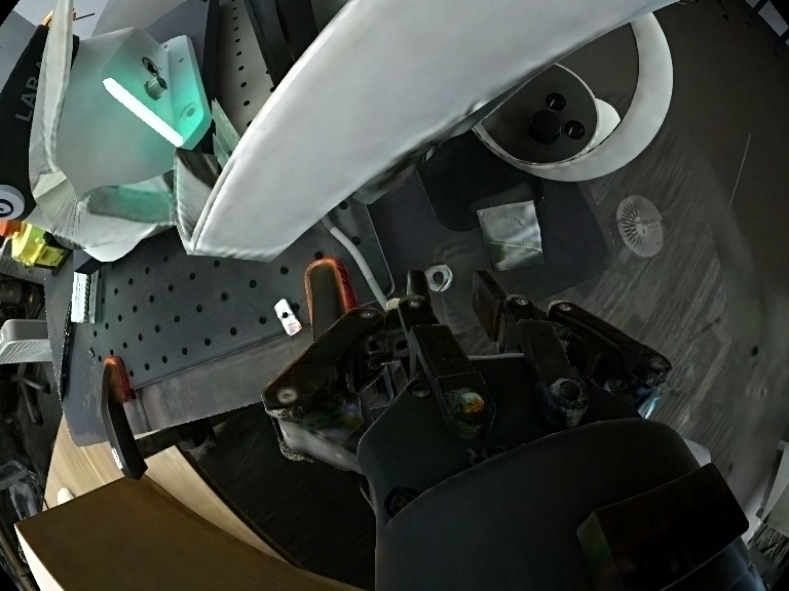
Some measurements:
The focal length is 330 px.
### Relative to my fingertips, how far to the side is the small packet at 504,238?
A: 0.04 metres to the right
B: 0.04 metres to the left
A

### Identify whether the small white block at 291,328 is left or right of the gripper in the image.
A: right
B: left
B

### Please state the horizontal and vertical adjustment that aligns the gripper's axis with the surface at 299,324.
A: 0.09 metres to the left, 0.03 metres up
B: 0.09 metres to the right, 0.03 metres down
C: 0.09 metres to the right, 0.03 metres up
D: 0.09 metres to the left, 0.03 metres down
D

### Which one is less far from the gripper tips: the washer at 437,287 or the surface at 442,215?
A: the washer at 437,287
B: the surface at 442,215
A

### Homework: in the wrist camera image, how far above or below the gripper axis is the small white block at 291,328?
A: 0.03 metres down
B: 0.03 metres up
A

### How far from the camera would you say the small white block at 291,328 is?
A: 0.20 metres
B: 0.79 metres
C: 0.50 metres
D: 0.31 metres
A

### Does the hand's line of travel pass the surface at 447,224 at a distance of 0.01 metres or less?
A: Yes
B: No
B

